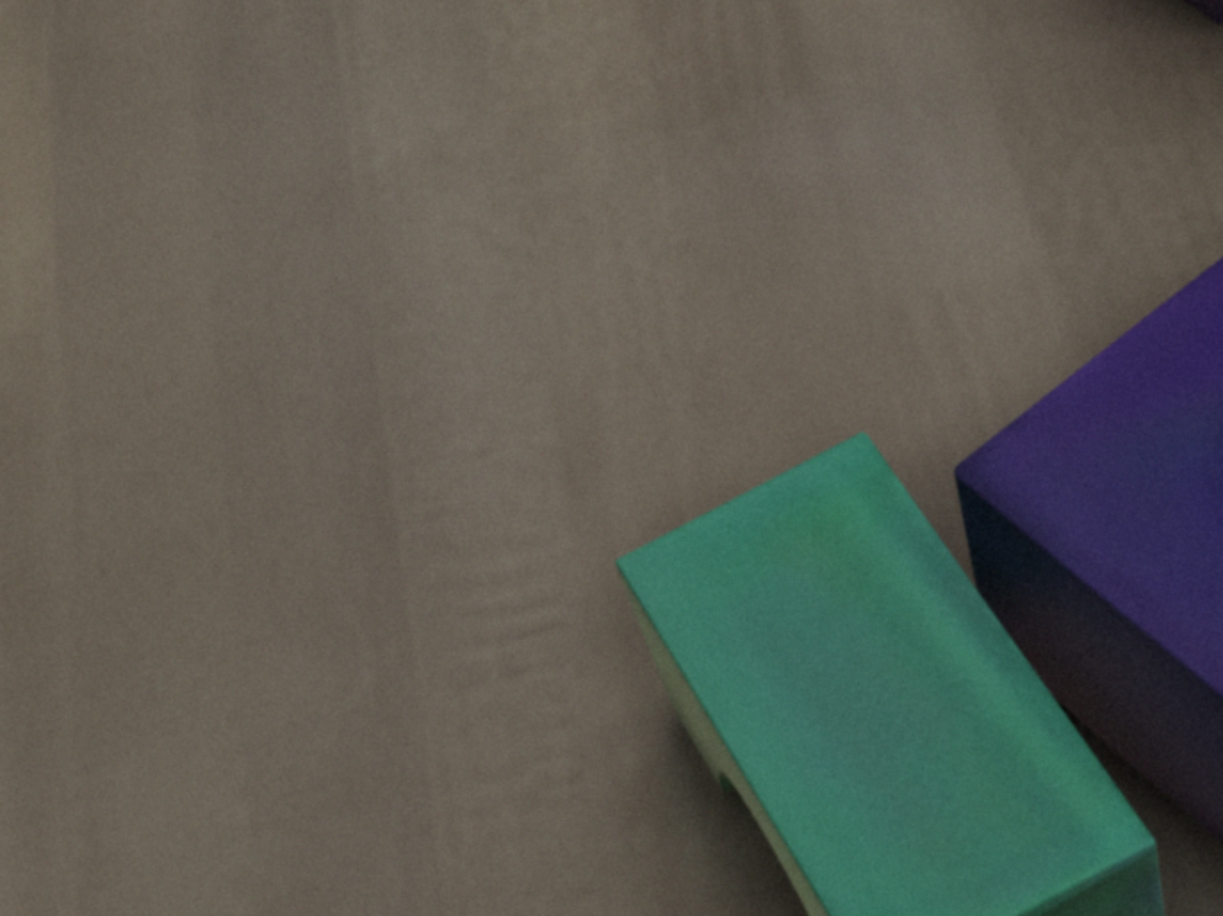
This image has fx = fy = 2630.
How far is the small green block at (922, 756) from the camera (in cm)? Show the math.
Real span: about 3.8 cm
Endpoints: (772, 845), (1044, 685)
Apparent span = sqrt((1044 - 772)^2 + (845 - 685)^2) = 316 px
Distance = focal length * real span / apparent span = 2630 * 3.8 / 316 = 31.6 cm
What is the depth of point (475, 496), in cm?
40.1
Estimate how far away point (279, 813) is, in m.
0.377
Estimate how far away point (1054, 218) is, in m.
0.407
